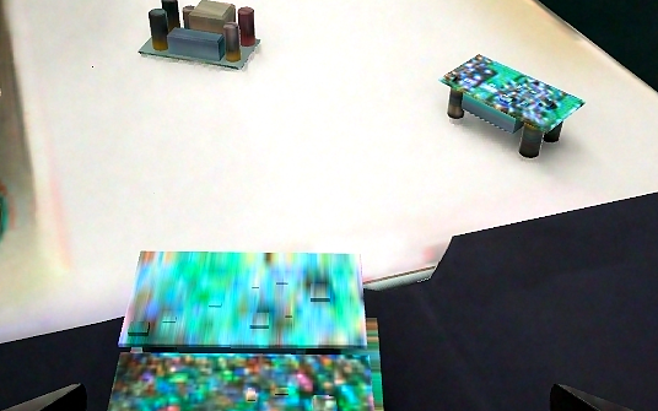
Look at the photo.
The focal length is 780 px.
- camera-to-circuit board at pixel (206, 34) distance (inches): 17
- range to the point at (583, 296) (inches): 11
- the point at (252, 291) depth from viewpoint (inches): 8
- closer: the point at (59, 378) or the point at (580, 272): point at (59, 378)
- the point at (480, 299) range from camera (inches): 11
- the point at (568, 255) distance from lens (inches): 11
